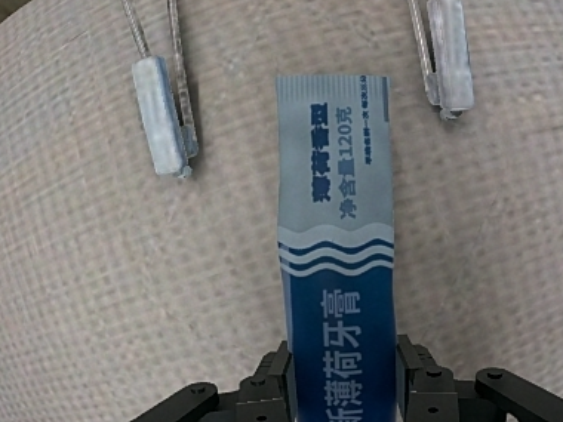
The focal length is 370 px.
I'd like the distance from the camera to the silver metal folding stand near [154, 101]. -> Around 7 in.
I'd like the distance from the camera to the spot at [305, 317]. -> Around 5 in.
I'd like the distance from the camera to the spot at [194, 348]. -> Around 8 in.
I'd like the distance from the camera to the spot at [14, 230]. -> Around 9 in.
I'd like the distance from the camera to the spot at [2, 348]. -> Around 9 in.
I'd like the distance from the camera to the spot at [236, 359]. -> Around 8 in.
